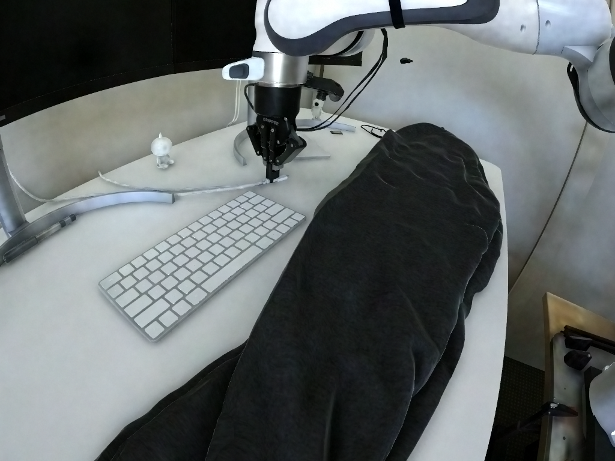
Work out how far the black trousers located at (383,253) is from the point at (438,35).
A: 940 millimetres
B: 1504 millimetres
A
Looking at this photo, what's the depth of the white keyboard located at (183,282)?
A: 314 millimetres
B: 501 millimetres
A
Compute the norm of the vector from the pen located at (23,248) to the white keyboard located at (183,282).
A: 282 millimetres
B: 180 millimetres
A
camera to the point at (95,65) distance pls
A: 43 millimetres
B: 82 millimetres
C: 157 millimetres
D: 300 millimetres
D
Distance between the point at (130,445) and the point at (263,68) please
A: 455 millimetres
B: 267 millimetres
A
